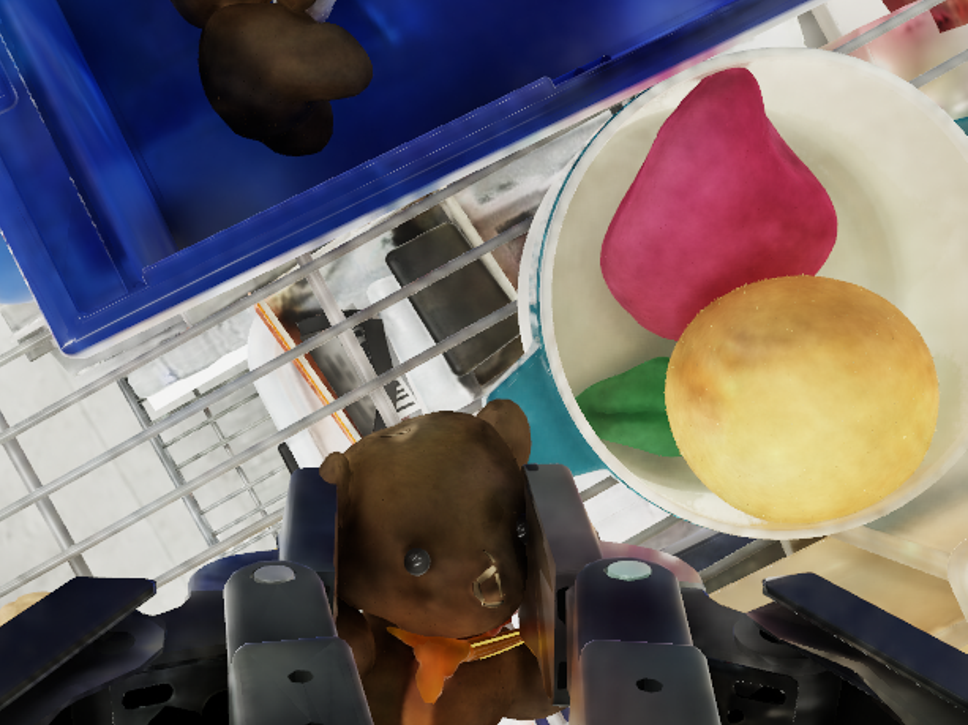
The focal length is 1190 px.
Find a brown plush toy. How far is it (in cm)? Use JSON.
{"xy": [273, 59], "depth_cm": 30.5}
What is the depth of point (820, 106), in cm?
33.5
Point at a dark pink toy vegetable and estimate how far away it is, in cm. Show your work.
Position in the image: (695, 240)
Opposite edges: (602, 274), (795, 153)
Size in the image = √((795 − 602)² + (274 − 153)²) = 228 px
Physical size ≈ 6.1 cm
Distance from the camera = focal length × physical size / size in the image = 1190 × 6.1 / 228 = 31.8 cm
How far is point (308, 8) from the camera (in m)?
0.329
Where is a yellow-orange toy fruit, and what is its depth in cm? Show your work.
Position in the image: (829, 384)
Opposite edges: (676, 440), (931, 355)
Size in the image = √((931 − 676)² + (440 − 355)²) = 269 px
Physical size ≈ 6.4 cm
Distance from the camera = focal length × physical size / size in the image = 1190 × 6.4 / 269 = 28.3 cm
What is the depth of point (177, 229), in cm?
34.8
